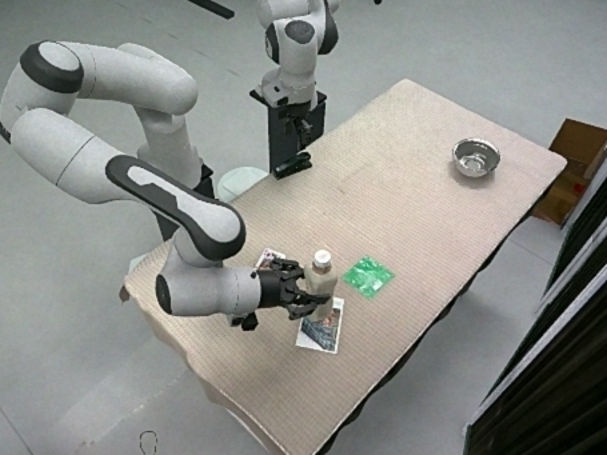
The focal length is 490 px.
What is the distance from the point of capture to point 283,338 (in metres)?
1.109

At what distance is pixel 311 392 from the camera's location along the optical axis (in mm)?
1035

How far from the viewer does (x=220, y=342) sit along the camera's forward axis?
1.097m

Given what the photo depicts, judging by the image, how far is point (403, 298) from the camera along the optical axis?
1184 mm

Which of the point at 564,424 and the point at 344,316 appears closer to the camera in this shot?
the point at 564,424

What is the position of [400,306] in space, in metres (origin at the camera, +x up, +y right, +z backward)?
(-0.185, 0.227, -1.170)

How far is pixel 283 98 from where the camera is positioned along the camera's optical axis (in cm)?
118.0

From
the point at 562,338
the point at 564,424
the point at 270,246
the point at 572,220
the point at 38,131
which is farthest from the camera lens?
the point at 572,220

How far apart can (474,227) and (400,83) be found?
651 mm

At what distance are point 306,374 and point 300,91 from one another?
0.655 m

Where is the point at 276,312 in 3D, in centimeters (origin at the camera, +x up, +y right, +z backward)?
(-19.9, -6.3, -114.8)

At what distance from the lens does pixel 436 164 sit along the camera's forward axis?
1471mm

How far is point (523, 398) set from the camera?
48.09 inches

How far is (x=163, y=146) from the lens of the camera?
4.060 ft

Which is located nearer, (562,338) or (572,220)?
(562,338)

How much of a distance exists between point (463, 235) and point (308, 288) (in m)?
0.516

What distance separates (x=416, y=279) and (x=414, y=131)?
0.557 meters
